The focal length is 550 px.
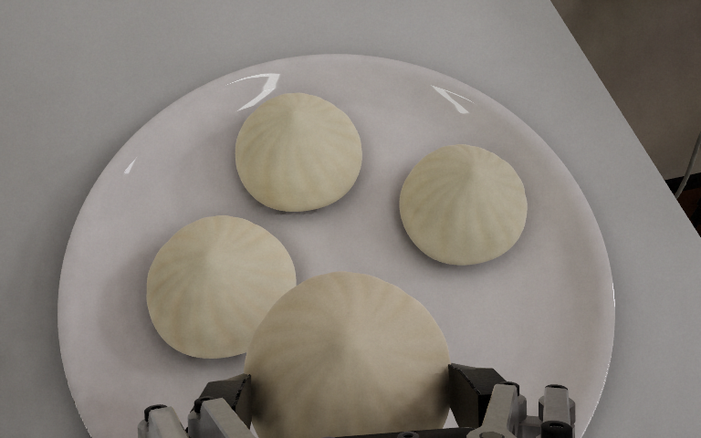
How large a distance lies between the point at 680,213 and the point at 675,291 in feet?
0.195

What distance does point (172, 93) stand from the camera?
1.338 ft

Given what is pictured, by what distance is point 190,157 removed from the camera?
36.7 cm

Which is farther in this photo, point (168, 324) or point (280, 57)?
point (280, 57)

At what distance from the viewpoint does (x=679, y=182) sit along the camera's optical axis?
4.006 ft

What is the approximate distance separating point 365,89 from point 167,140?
142 millimetres

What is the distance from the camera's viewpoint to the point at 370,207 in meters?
0.358

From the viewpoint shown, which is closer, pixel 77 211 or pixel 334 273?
pixel 334 273

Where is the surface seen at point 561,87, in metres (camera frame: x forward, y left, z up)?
(0.423, -0.163, 0.102)

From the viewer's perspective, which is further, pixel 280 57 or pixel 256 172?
pixel 280 57

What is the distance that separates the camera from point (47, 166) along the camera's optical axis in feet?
1.224

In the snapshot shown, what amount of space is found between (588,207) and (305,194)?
0.574 feet

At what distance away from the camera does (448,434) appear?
13.5 centimetres

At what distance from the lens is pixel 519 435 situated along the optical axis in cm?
15.8

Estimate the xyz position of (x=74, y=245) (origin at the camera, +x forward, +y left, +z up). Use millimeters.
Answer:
(316, 159, -16)

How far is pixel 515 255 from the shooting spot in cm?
34.3

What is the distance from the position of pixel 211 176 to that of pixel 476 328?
19.6 cm
